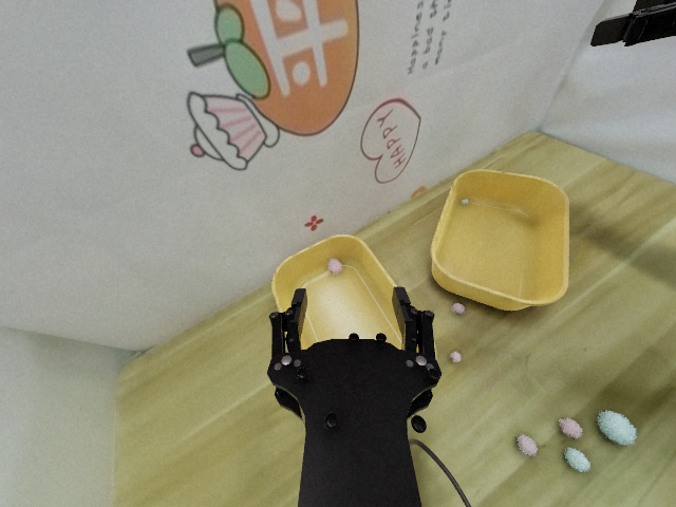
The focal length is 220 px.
how far left-right is the yellow bin at (x=481, y=264) relative to the hand
right 0.232 m
In order to align with the point at (x=192, y=389), should the arm translate left or right?
left
What forward distance along the gripper's axis separates the fingertips from the yellow bin at (x=481, y=264)?
~0.174 m
How far is the point at (x=232, y=395) displaced sideways from the gripper fingers?
left 0.167 m
